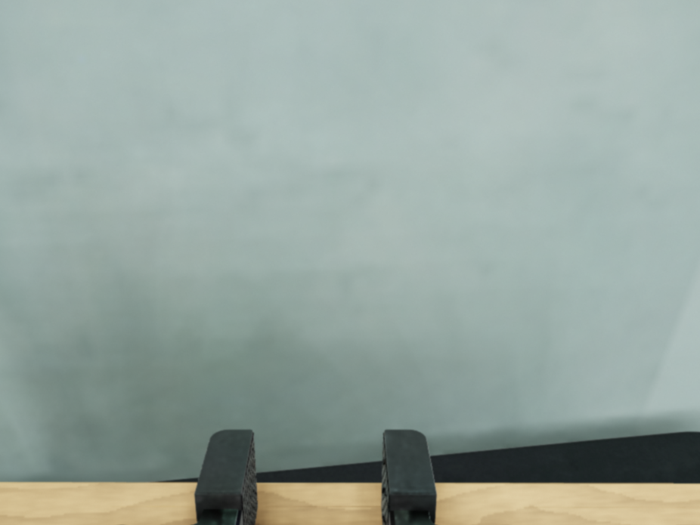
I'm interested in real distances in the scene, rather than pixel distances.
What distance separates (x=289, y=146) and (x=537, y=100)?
0.094 meters

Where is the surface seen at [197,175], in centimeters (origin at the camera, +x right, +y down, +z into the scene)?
(-5.7, -3.3, 26.8)

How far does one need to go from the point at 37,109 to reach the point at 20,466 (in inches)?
7.73

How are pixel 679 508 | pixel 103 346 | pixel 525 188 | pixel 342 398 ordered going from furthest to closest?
1. pixel 342 398
2. pixel 103 346
3. pixel 525 188
4. pixel 679 508

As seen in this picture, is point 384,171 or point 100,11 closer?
point 100,11

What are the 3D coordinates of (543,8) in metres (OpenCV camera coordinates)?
(0.067, -0.087, 0.246)

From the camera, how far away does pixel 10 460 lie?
0.350 meters

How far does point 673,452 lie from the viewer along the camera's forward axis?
1.205 feet

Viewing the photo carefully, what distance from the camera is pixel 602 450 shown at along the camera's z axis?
368 mm

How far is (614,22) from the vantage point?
0.252 meters

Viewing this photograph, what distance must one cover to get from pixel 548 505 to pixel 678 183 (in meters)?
0.200

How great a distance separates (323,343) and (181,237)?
0.085m

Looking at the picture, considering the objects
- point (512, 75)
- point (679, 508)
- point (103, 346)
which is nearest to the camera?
point (679, 508)

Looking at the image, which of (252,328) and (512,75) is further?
(252,328)

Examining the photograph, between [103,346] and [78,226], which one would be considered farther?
[103,346]

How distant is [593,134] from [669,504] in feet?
0.555

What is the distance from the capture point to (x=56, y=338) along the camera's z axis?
0.307 meters

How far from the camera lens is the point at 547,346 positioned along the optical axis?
35.0 cm

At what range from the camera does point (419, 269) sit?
310 mm

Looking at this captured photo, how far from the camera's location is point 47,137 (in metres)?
0.250

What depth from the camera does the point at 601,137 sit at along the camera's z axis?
281 mm

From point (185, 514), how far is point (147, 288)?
0.166 metres

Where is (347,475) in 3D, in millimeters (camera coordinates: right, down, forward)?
(-1, 105, 355)
